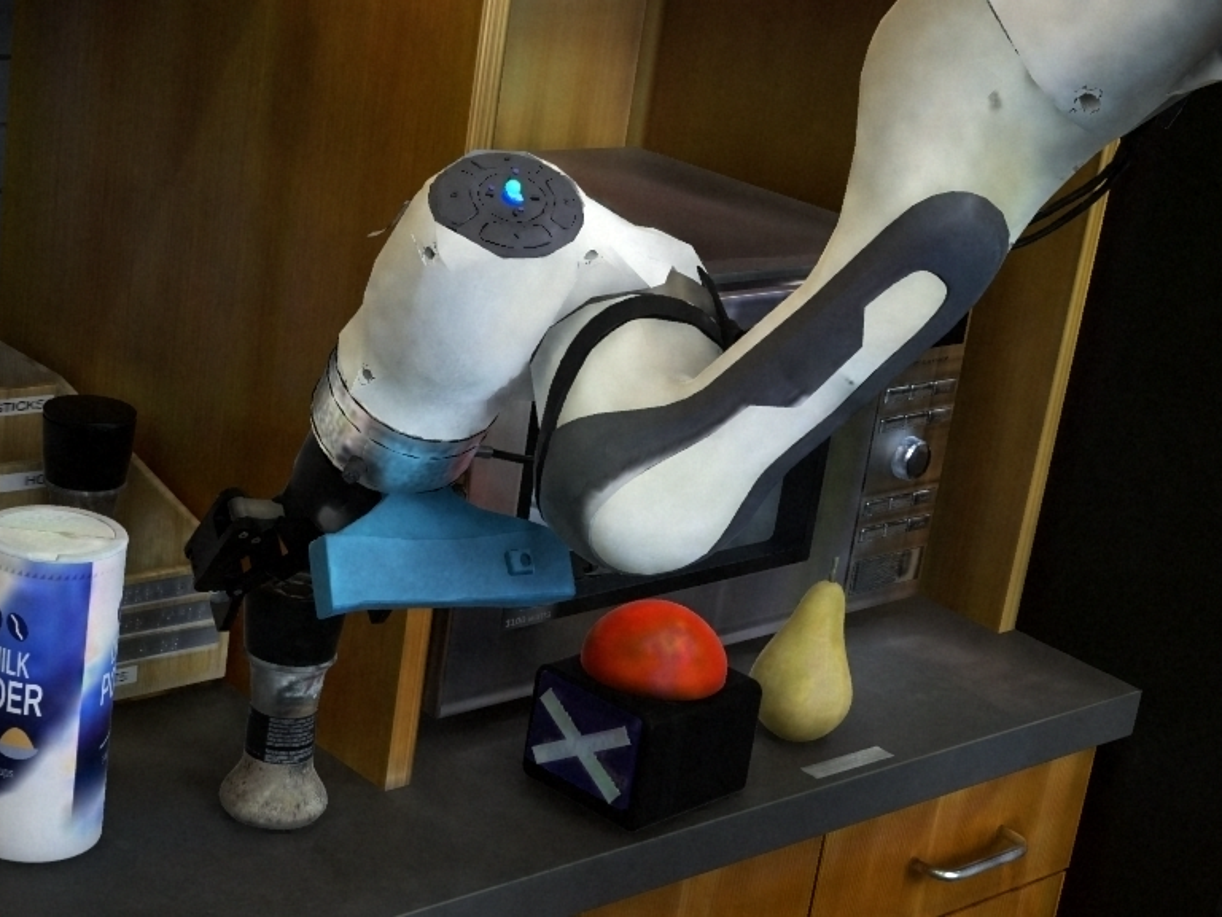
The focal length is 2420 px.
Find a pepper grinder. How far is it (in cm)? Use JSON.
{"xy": [96, 448], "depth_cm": 151.4}
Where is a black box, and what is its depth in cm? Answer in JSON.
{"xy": [643, 757], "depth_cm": 141.7}
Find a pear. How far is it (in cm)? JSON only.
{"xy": [801, 663], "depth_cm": 156.9}
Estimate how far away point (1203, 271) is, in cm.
170.2
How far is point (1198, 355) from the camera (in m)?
1.712
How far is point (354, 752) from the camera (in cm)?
146.1
